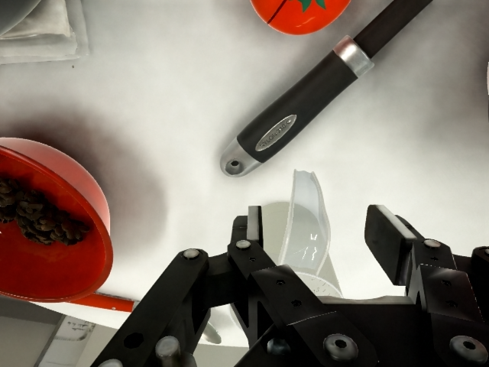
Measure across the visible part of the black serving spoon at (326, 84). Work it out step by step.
Actual size ≈ 2.3 cm
Edges: (311, 68), (336, 96)
Size in pixels = √((336 − 311)² + (96 − 68)²) = 38 px
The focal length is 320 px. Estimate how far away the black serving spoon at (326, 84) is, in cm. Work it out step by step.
Depth = focal length × actual size ÷ size in pixels = 320 × 2.3 ÷ 38 = 19.4 cm
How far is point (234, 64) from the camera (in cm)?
22.1
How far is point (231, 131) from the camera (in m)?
0.248
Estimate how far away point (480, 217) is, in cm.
27.6
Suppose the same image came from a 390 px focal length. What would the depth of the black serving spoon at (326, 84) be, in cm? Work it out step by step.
Depth = focal length × actual size ÷ size in pixels = 390 × 2.3 ÷ 38 = 23.6 cm
